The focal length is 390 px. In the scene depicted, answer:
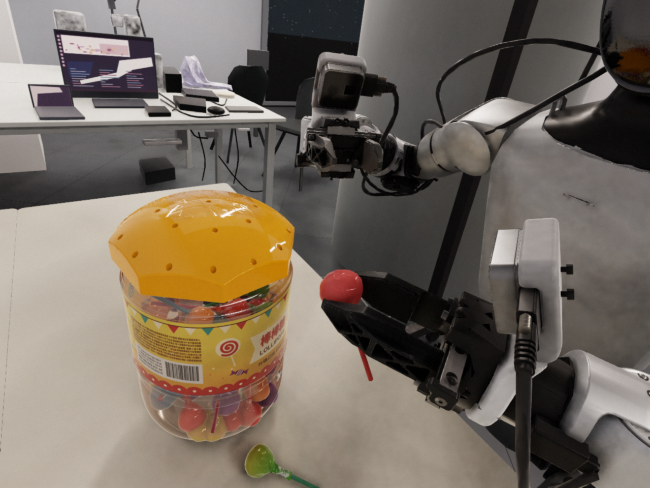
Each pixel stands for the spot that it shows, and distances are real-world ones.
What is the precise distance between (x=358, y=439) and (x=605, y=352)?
25.8 cm

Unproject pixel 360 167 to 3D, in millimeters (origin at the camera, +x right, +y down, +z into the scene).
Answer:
(39, -83, 420)

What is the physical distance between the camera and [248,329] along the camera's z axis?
1.008 feet

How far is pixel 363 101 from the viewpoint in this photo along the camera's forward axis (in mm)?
1812

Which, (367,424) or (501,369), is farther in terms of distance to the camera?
(367,424)

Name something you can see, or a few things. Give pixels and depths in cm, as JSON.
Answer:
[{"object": "green lollipop", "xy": [262, 454], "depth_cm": 33.8}, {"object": "red lollipop", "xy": [332, 283], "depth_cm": 24.3}]

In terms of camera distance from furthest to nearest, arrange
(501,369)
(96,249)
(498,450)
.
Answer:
(498,450)
(96,249)
(501,369)

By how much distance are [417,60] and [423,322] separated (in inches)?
59.85

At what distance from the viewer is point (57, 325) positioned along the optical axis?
1.570 ft

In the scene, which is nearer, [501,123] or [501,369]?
[501,369]

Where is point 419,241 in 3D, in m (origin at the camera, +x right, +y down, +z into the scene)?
(0.447, -0.011, 1.823)

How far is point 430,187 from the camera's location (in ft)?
5.568

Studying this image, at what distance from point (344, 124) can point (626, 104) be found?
242mm

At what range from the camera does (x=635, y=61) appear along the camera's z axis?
288 mm

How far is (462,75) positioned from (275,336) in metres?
1.460

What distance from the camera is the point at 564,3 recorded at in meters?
1.342

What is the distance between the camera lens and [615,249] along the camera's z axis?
12.64 inches

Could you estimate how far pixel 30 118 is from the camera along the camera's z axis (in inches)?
55.61
